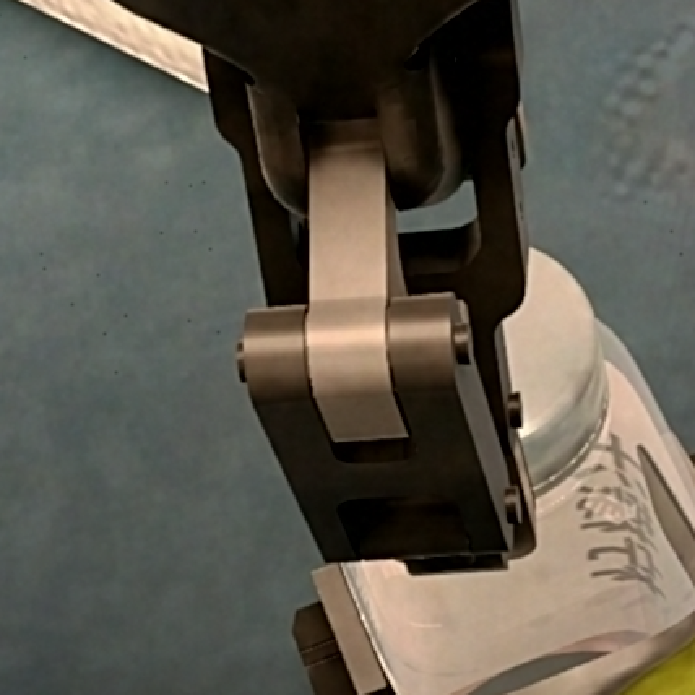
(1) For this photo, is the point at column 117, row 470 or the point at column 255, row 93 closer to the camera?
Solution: the point at column 255, row 93
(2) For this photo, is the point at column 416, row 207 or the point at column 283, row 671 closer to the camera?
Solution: the point at column 416, row 207
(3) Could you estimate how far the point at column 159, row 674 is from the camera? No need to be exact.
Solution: 65 centimeters
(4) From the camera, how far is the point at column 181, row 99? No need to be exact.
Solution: 73 centimeters
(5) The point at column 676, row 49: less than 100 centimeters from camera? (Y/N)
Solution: Y
